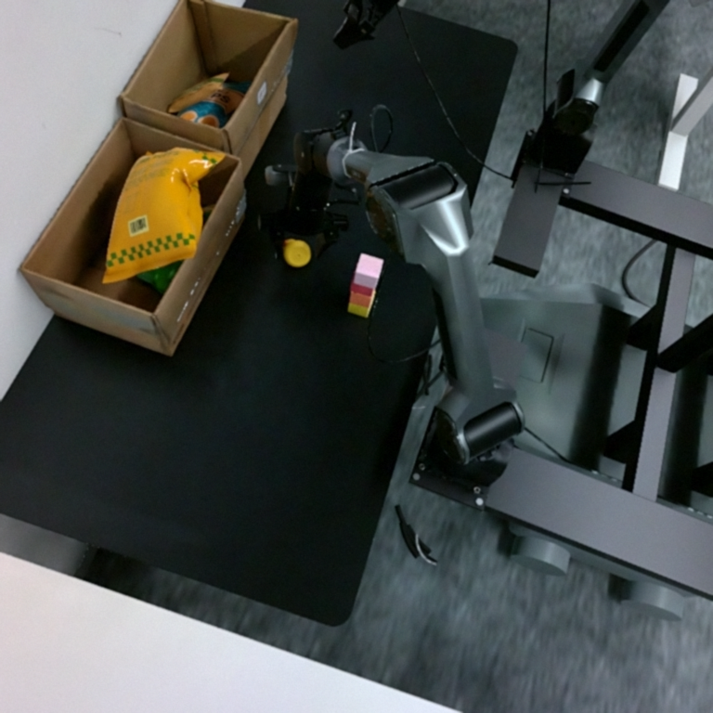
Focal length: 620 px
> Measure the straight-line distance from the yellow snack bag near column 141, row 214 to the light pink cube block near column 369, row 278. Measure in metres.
The yellow snack bag near column 141, row 214 and the light pink cube block near column 369, row 278 are 0.339m apart.
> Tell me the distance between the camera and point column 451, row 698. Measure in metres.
The estimated depth of point column 451, row 698 from the camera is 1.511m.
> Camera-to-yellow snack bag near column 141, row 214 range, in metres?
The yellow snack bag near column 141, row 214 has a depth from the camera of 0.873m.
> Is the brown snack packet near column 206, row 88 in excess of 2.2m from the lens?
No
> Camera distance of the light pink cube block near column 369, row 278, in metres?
The photo places the light pink cube block near column 369, row 278 at a depth of 0.948m.
